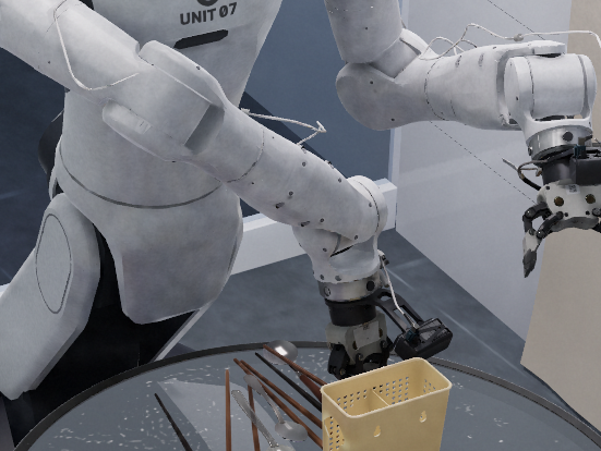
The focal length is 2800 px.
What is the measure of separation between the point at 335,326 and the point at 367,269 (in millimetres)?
87

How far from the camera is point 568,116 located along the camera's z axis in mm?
3412

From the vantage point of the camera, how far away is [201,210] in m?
3.530

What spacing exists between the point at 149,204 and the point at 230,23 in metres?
0.302

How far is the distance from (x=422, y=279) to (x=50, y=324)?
149.6 centimetres

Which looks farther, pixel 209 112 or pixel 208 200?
pixel 208 200

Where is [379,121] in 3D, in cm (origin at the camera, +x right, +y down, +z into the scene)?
(10.2, -13.5, 363.0)

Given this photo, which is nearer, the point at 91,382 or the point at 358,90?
the point at 358,90

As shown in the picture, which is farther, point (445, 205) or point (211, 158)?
point (445, 205)

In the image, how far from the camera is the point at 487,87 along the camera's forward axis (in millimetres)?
3445

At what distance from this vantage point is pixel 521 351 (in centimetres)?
490.8

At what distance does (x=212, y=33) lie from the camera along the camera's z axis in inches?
131.12

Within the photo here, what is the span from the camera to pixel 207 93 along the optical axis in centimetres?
315.4

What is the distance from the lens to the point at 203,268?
358.8 cm

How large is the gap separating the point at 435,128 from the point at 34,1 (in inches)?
75.22

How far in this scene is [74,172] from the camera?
3.527 meters

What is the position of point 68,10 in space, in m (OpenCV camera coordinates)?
(-0.264, -0.245, 3.188)
